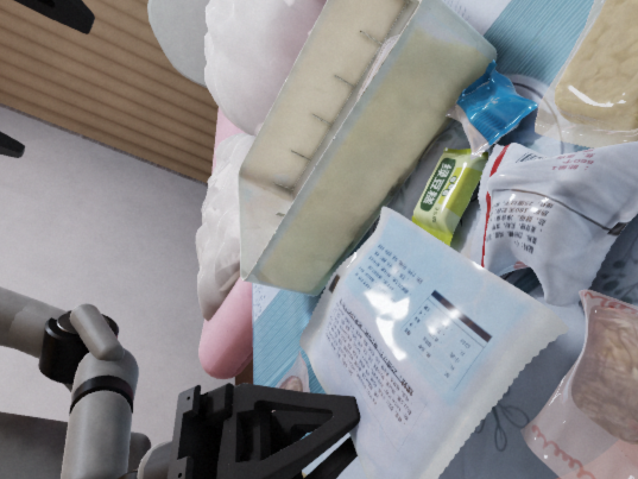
depth reading for the blue packet at (x=491, y=117):
329 millimeters
camera range to the clear snack packet at (x=594, y=423):
207 millimeters
farther item, the yellow pastry packet at (x=607, y=81) vs the cream storage box at (x=295, y=237):
the cream storage box
point-to-point distance the large pale blue snack bag at (x=434, y=338)–the blue packet at (x=491, y=117):
183 millimeters
dist the white snack bag at (x=543, y=202) to the cream storage box at (x=295, y=237):
256 millimeters
depth reading for the spot at (x=460, y=338):
218 millimeters
